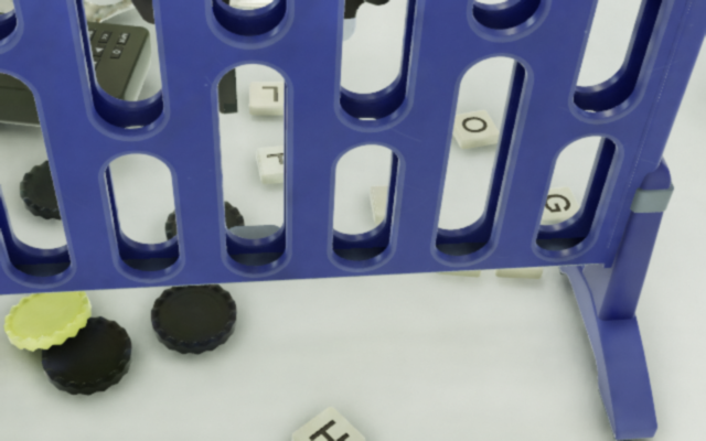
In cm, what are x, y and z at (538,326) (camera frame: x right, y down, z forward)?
(7.3, 4.2, 40.7)

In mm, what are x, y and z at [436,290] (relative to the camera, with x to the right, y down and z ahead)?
(33, 28, 417)

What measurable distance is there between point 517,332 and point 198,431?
128 mm

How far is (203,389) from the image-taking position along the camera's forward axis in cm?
38.0

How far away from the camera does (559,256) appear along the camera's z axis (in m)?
0.361

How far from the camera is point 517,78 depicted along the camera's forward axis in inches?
12.44

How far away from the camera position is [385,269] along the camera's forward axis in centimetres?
35.5

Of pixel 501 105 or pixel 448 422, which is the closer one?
pixel 448 422

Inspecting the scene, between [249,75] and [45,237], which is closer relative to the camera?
[45,237]

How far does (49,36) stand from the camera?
0.271m

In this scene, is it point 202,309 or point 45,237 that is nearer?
point 202,309

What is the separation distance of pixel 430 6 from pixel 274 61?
4.5 centimetres

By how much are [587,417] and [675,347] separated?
0.169ft

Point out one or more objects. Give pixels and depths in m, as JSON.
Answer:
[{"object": "yellow disc", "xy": [45, 318], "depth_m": 0.387}, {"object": "black disc", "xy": [214, 309], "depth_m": 0.399}]

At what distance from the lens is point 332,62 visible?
0.288m

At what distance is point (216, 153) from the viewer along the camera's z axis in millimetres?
307

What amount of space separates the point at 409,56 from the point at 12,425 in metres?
0.194

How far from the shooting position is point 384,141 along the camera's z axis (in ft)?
1.022
